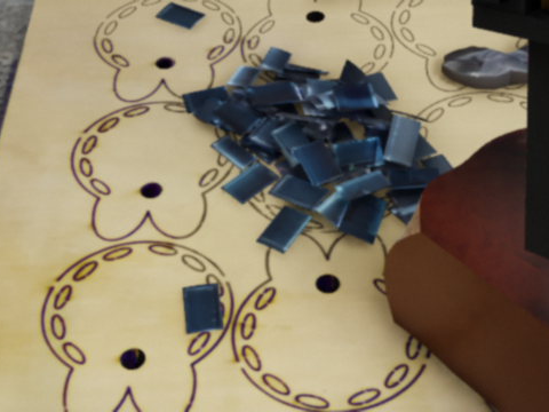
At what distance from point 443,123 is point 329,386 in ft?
0.539

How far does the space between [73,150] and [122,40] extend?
89 millimetres

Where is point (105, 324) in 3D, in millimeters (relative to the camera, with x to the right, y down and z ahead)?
(-73, 51, 422)

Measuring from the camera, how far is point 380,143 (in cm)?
47.7

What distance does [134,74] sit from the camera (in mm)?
534

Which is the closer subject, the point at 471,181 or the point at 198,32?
the point at 471,181

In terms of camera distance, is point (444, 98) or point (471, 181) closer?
point (471, 181)

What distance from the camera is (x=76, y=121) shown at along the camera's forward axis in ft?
1.674

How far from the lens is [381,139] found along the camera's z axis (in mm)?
489

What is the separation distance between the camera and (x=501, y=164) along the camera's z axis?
0.379 metres

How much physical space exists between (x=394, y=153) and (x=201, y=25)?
15.5 cm

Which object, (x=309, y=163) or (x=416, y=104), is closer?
(x=309, y=163)

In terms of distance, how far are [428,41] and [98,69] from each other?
0.181 m

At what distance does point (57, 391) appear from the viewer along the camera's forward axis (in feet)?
1.314

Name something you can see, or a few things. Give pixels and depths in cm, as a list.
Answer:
- flat dark blue blank (316, 167): 46.4 cm

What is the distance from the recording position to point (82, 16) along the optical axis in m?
0.571

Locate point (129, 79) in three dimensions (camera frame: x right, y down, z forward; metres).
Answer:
(-0.078, -0.068, 0.531)

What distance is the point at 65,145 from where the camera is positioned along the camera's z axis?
498 mm
